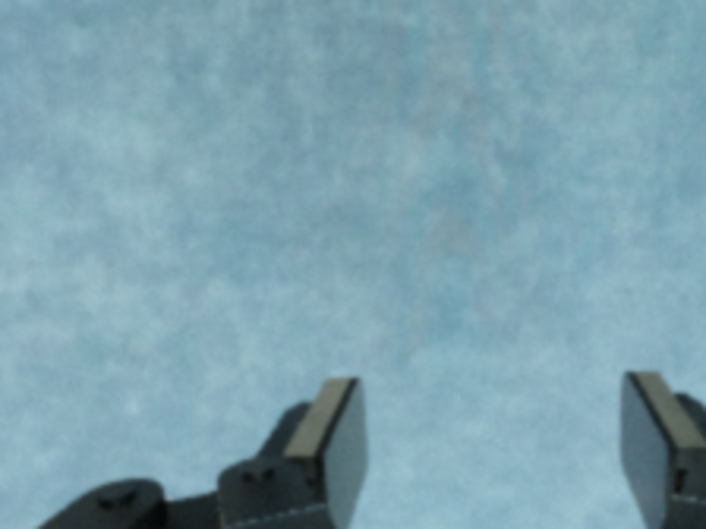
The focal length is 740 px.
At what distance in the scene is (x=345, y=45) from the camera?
0.426 m

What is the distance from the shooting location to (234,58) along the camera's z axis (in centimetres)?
43.9

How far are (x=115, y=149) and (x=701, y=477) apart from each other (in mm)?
421

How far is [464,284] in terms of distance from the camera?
44.5 centimetres

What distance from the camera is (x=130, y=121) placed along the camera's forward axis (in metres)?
0.459

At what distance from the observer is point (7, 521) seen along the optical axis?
54.2 centimetres

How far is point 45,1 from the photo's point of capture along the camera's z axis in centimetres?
45.1

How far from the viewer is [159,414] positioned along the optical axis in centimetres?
50.2

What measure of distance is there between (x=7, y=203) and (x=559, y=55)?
0.333 metres

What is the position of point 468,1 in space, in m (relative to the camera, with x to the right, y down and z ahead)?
(0.065, -0.143, 0.408)

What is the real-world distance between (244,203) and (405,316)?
0.116 meters

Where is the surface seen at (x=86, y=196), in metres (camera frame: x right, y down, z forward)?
(-0.150, -0.038, 0.475)

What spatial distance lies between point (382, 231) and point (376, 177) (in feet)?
0.104

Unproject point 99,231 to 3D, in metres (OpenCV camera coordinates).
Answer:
(-0.145, -0.018, 0.479)

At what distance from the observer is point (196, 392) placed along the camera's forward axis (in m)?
0.494

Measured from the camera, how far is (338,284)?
1.509ft
